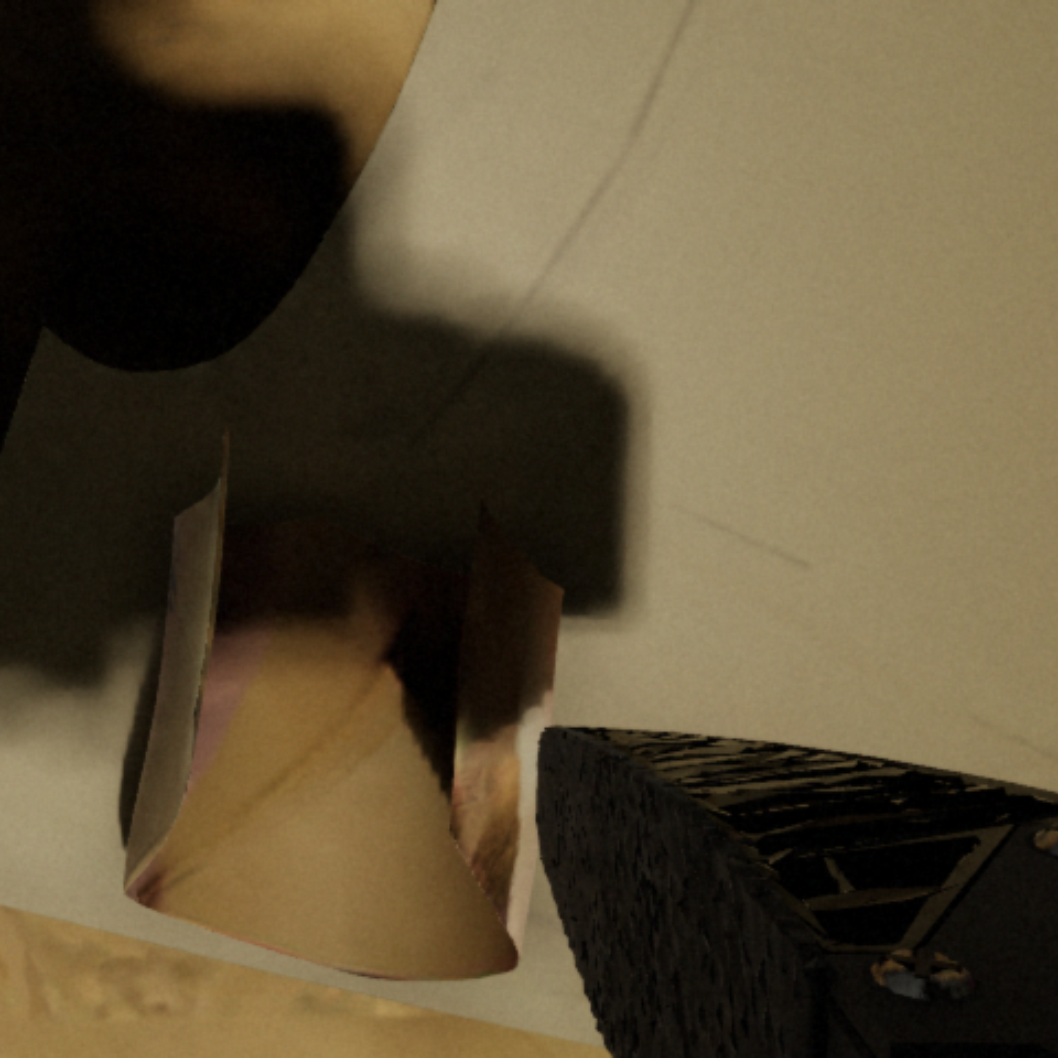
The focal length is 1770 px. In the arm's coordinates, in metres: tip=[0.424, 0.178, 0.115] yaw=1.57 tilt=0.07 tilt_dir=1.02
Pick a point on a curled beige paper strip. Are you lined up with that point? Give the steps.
Curled beige paper strip: at (371, 697)
Spot straight below the gripper: (183, 699)
Offset right in the picture: about 0.023 m
Offset up in the picture: about -0.008 m
Picture right, in the arm's axes = (cos(yaw), sin(yaw)) = (cos(1.57), sin(1.57)) = (0.001, 1.000)
Picture up, in the arm's axes = (-sin(yaw), cos(yaw)) = (-1.000, 0.001)
Move = offset right * picture right + offset up * picture up = 0.023 * (0.001, 1.000) + (-0.008) * (-1.000, 0.001) = (0.008, 0.023) m
Target = tip + move = (0.424, 0.178) + (0.008, 0.023) = (0.432, 0.201) m
Length of the move = sqrt(0.008^2 + 0.023^2) = 0.024 m
Lined up (within 0.02 m)? 0.024 >= 0.02, so no
